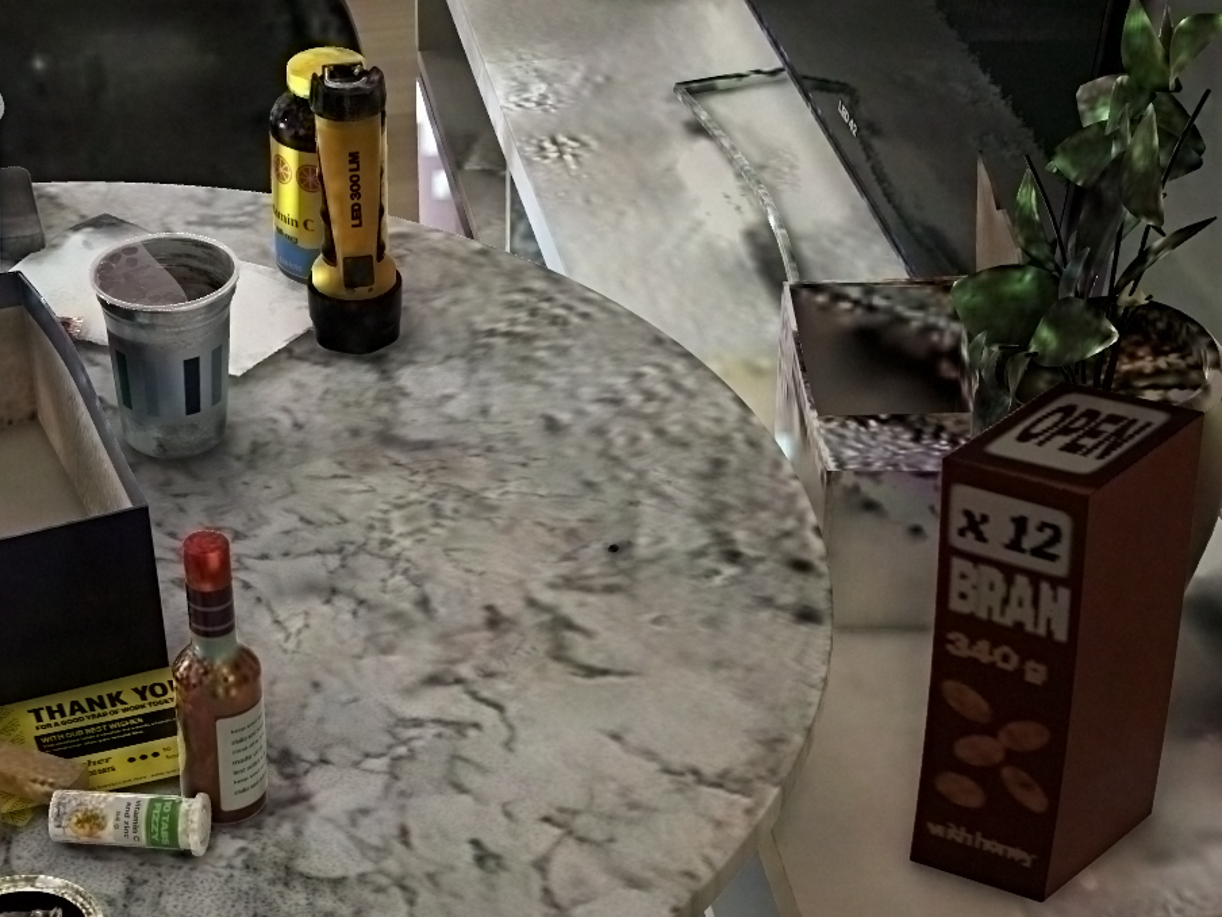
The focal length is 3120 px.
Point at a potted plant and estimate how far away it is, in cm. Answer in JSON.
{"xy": [1123, 169], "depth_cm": 176.3}
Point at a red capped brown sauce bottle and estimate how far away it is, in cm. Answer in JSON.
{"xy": [216, 732], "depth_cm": 171.8}
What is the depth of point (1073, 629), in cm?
180.3
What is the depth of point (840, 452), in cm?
209.0
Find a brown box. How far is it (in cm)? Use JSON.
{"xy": [1053, 772], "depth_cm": 185.9}
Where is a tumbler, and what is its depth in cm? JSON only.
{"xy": [161, 379], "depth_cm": 202.8}
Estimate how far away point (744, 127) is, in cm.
277.0
